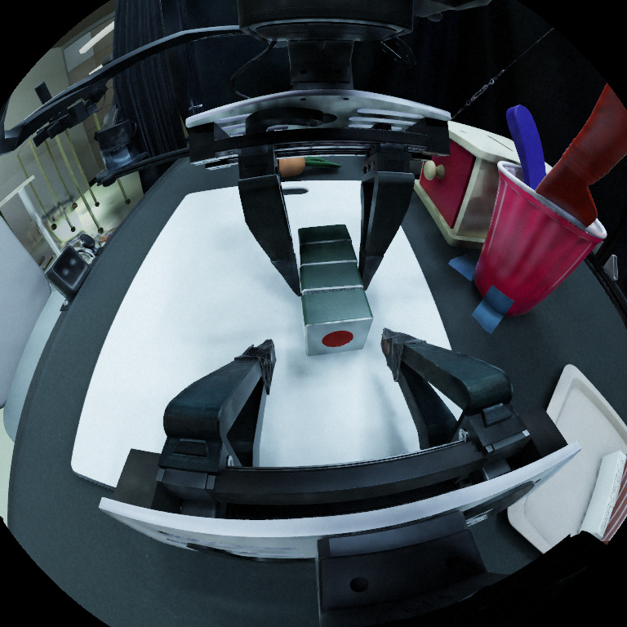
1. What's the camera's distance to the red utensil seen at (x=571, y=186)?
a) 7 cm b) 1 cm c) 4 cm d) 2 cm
a)
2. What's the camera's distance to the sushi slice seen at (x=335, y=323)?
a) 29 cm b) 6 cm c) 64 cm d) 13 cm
d)
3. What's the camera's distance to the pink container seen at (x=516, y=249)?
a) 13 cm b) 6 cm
a)
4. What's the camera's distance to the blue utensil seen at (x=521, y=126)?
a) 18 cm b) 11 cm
b)
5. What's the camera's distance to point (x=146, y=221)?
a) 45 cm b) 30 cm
b)
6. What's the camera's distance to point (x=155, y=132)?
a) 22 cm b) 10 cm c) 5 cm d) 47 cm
d)
